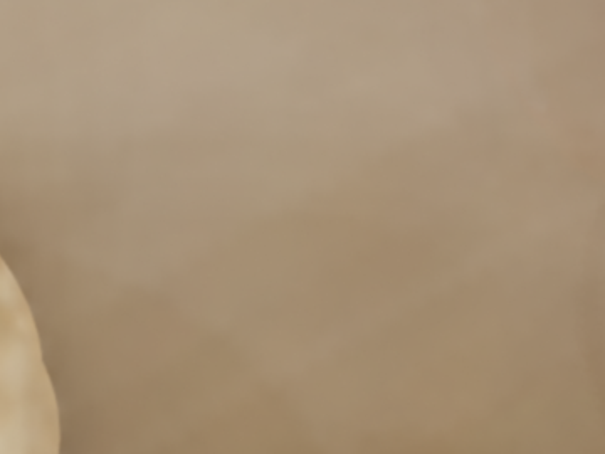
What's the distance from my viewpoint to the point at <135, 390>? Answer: 0.693 meters
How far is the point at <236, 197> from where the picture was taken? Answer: 0.701 meters
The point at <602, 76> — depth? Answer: 0.707 meters
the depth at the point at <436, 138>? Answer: 0.704 meters
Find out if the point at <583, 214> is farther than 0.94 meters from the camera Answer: no
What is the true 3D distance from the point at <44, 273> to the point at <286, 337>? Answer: 0.042 meters
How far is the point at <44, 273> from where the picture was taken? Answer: 0.697 meters
